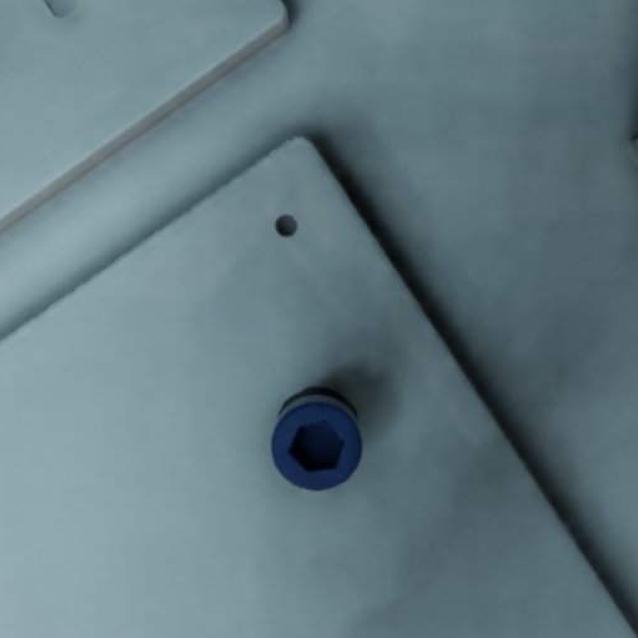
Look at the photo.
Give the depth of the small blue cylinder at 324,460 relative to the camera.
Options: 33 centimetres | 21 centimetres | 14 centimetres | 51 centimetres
14 centimetres
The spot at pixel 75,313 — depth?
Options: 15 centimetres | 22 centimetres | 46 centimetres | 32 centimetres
15 centimetres
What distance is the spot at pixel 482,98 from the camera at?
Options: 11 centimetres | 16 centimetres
16 centimetres
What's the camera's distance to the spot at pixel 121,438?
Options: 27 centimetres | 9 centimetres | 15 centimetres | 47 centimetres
15 centimetres
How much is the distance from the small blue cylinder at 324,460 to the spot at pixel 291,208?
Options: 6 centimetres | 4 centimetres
4 centimetres
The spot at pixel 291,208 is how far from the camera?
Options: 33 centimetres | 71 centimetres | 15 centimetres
15 centimetres
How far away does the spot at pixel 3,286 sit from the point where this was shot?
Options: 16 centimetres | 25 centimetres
16 centimetres
